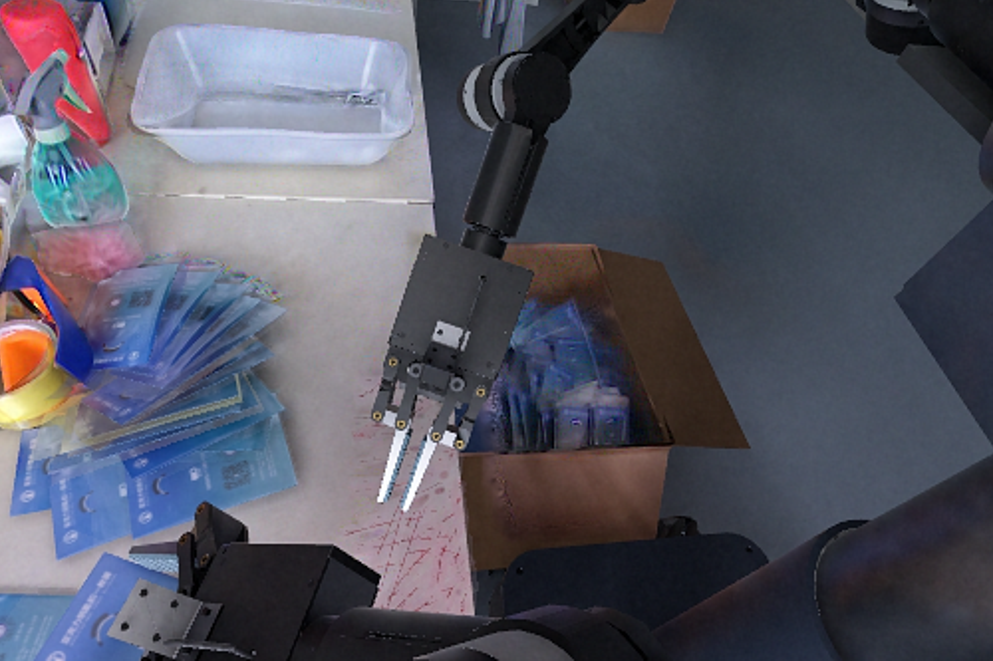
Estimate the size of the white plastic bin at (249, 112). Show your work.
Actual span: about 33.6 cm
Opposite edges: (135, 94), (411, 94)
Span in pixels = 411 - 135 = 276 px
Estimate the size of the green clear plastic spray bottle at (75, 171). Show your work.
Actual span: about 9.2 cm
Opposite edges: (69, 138), (85, 226)
Span in pixels = sqrt((85 - 69)^2 + (226 - 138)^2) = 89 px
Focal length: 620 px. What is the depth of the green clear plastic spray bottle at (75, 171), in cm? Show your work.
Depth = focal length * actual span / span in pixels = 620 * 9.2 / 89 = 64.1 cm
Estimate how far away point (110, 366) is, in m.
0.585
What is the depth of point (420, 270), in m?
0.493
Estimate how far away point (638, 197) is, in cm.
210.3
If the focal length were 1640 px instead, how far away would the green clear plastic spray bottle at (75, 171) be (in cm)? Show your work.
Depth = focal length * actual span / span in pixels = 1640 * 9.2 / 89 = 169.5 cm
